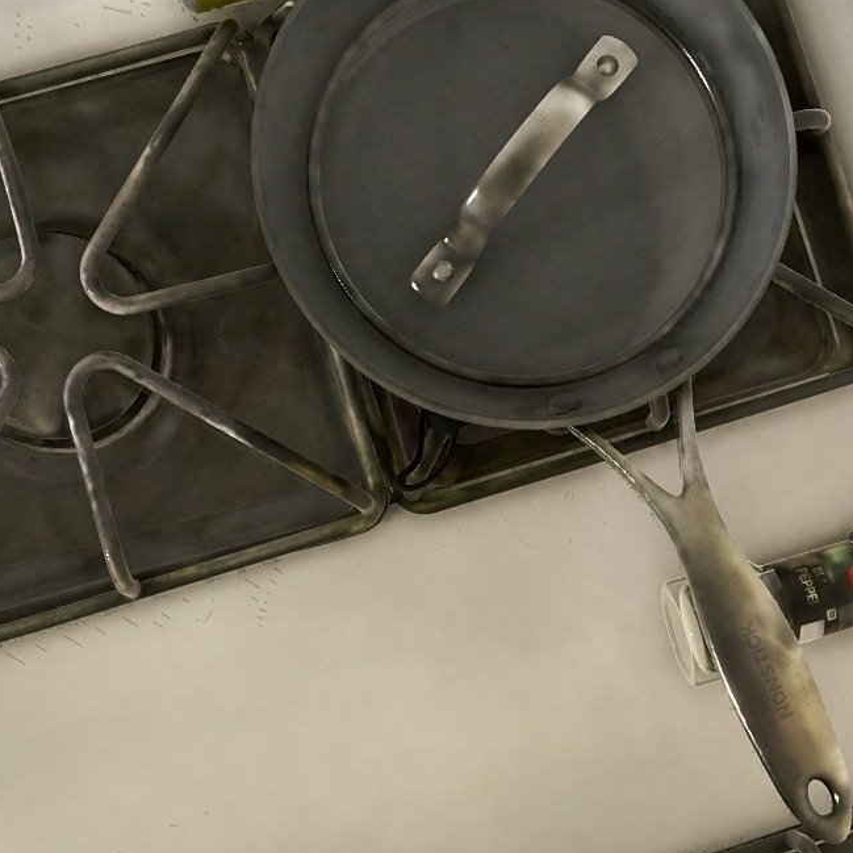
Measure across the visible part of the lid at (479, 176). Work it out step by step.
True size ≈ 16.8 cm
Edges: (306, 176), (737, 176)
Size in the image = 737 - 306 = 431 px
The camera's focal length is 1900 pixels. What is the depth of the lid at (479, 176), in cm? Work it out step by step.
Depth = focal length · true size / size in the image = 1900 · 16.8 / 431 = 74.1 cm
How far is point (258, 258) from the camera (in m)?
0.805
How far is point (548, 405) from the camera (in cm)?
72.2
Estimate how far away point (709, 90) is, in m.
0.744
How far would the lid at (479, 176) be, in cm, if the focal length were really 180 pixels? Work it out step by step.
Depth = focal length · true size / size in the image = 180 · 16.8 / 431 = 7.0 cm
